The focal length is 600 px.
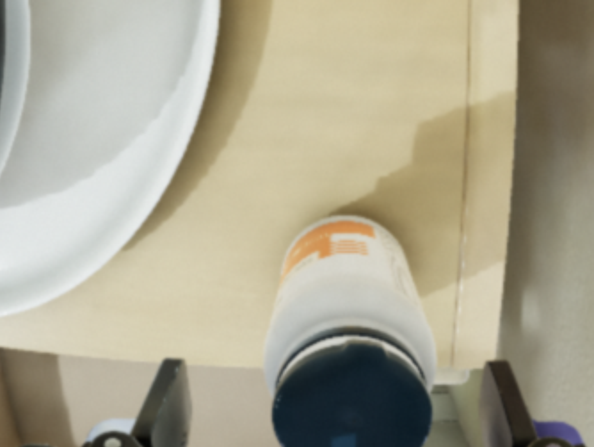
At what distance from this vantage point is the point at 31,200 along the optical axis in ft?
0.763

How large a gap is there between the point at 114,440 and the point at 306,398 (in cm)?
4.7

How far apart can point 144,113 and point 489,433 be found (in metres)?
0.162

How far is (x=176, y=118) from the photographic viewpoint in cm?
21.5

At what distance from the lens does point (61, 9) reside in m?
0.211

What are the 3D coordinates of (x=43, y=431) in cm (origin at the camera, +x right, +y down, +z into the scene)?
(-22.8, 18.9, 48.9)

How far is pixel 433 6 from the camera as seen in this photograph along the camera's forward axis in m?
0.212

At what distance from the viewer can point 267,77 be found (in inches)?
8.79

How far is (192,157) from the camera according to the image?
0.233 meters

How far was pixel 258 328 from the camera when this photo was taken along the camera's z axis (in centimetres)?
25.1

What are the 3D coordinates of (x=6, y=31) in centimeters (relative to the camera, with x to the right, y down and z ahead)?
(-8.4, -5.3, 15.2)

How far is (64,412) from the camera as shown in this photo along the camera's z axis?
48.0 cm

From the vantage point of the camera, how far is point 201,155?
0.764 feet

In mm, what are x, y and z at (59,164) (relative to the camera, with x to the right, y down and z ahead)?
(-95, -22, 228)
